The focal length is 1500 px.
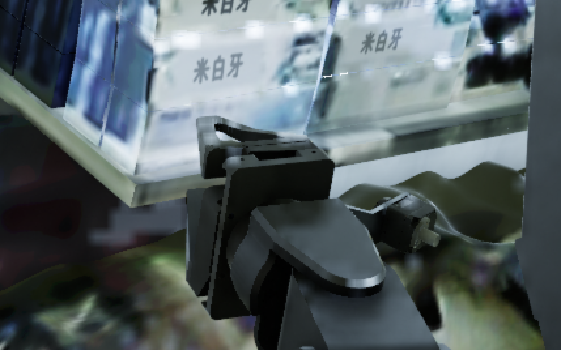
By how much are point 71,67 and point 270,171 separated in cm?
61.7

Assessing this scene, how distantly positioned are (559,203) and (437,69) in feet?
3.630

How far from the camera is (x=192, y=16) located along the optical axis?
4.326 feet

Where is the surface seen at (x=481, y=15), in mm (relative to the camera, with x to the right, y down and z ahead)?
(223, -178, 1675)

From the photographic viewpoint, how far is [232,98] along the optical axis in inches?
54.80

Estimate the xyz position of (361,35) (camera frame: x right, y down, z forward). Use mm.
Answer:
(81, -139, 1505)

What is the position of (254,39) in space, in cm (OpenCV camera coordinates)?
(-2.4, -12.5, 138.8)

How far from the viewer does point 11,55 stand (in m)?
1.452

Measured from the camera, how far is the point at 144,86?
1313 mm

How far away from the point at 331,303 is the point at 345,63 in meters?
0.770

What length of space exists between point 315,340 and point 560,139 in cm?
24.1

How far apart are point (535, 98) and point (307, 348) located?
22.8 centimetres

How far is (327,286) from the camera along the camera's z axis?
2.512 ft

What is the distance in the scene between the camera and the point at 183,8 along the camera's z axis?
4.289 ft

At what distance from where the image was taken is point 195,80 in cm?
134.7

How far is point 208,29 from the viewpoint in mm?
1340

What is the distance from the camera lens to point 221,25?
1.350 m
